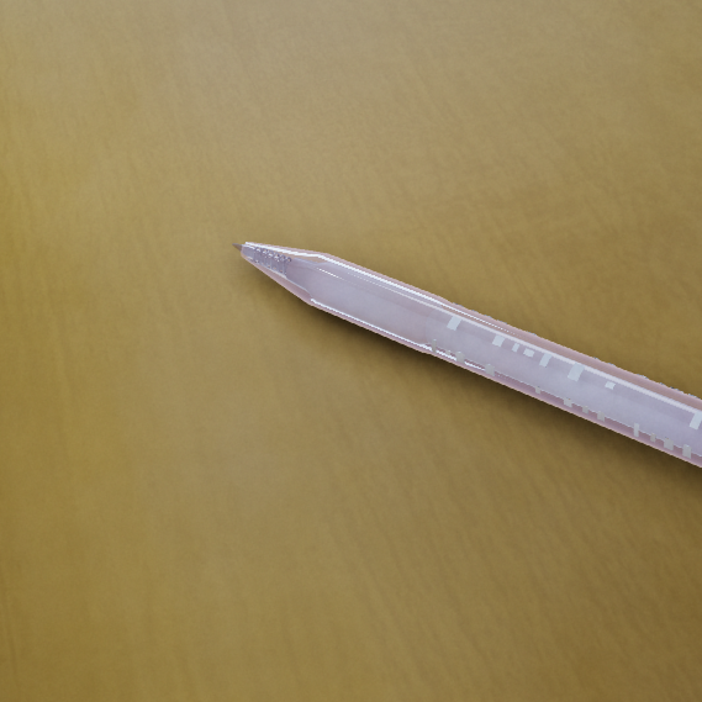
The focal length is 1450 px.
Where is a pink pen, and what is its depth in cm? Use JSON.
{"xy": [439, 334], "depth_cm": 27.0}
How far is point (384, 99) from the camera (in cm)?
33.8
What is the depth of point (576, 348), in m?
0.27
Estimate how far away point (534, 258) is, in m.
0.29
